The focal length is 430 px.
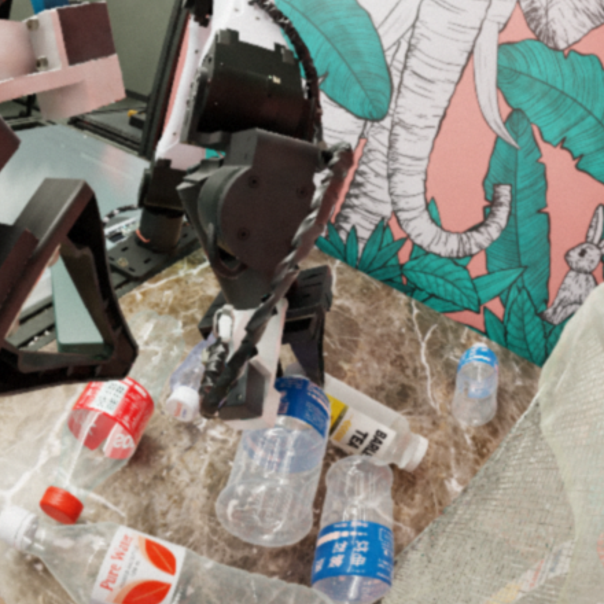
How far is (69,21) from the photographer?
0.12 m

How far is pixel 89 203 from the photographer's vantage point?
0.10 meters

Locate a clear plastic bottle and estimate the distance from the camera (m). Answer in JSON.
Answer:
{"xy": [100, 450], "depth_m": 0.275}

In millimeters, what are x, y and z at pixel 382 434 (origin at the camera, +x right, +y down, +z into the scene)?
(81, 130, 404)

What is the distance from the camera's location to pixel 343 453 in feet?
1.42

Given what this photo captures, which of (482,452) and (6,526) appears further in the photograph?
(482,452)

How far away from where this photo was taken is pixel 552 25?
0.54m

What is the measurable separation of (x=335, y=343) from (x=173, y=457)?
0.30m

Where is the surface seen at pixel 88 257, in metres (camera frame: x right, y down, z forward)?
(-0.059, -0.012, 0.107)

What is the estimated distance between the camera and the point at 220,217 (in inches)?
7.97

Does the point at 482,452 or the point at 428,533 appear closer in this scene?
the point at 428,533

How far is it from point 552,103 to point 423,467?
0.63m

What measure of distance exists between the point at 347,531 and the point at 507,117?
690mm

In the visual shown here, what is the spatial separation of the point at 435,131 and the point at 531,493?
0.67 metres

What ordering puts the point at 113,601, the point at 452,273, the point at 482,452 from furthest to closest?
the point at 452,273 > the point at 482,452 > the point at 113,601

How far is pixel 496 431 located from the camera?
55.4 centimetres

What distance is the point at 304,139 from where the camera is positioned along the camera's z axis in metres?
0.29

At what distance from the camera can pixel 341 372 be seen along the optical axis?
542mm
